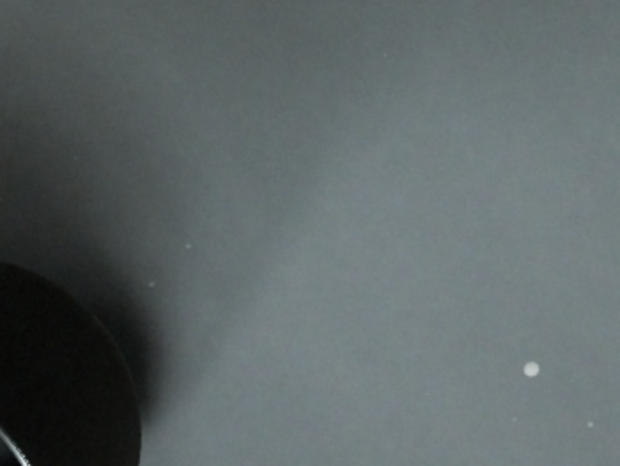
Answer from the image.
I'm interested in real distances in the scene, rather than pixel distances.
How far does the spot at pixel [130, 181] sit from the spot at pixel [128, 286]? ~1.6 centimetres
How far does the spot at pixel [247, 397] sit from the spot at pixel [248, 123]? ~4.3 centimetres
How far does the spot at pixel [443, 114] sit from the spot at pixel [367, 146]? ~1.2 centimetres
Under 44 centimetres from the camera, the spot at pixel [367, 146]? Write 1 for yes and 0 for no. 1
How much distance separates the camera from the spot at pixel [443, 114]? ~17.5 centimetres
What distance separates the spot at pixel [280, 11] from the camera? ~17.4 centimetres
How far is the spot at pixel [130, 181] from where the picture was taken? ~18.3 centimetres
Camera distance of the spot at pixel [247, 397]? ~18.9 centimetres
